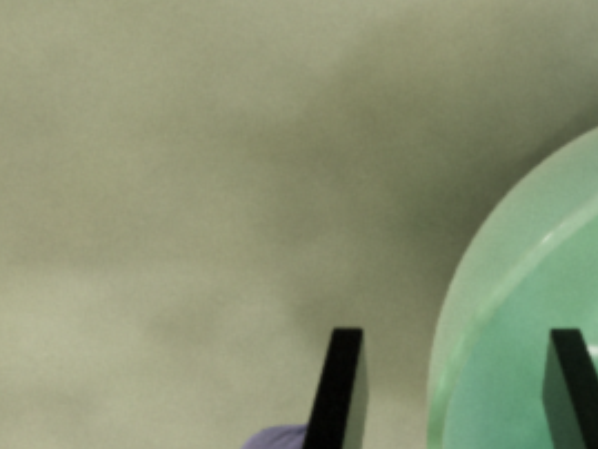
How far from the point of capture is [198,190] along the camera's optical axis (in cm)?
17.2

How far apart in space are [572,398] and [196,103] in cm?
12.0

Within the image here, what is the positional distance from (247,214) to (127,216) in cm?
3.4

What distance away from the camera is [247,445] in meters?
0.103

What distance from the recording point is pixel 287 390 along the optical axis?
0.205 metres

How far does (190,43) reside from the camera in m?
0.153

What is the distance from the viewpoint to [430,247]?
0.173 metres

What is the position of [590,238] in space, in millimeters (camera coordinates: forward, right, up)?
(162, 95, -4)

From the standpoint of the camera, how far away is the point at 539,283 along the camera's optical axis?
0.170 m

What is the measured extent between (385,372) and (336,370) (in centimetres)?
9.2

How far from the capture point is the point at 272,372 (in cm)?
20.2

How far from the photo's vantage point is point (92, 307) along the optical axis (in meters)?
0.194

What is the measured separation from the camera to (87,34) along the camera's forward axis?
156 mm

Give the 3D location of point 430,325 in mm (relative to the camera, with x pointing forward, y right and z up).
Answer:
(187, 47, -36)

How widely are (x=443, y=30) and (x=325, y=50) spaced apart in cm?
3.1

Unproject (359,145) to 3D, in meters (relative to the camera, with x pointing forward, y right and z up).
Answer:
(0.160, 0.019, 0.022)

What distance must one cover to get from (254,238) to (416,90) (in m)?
0.067
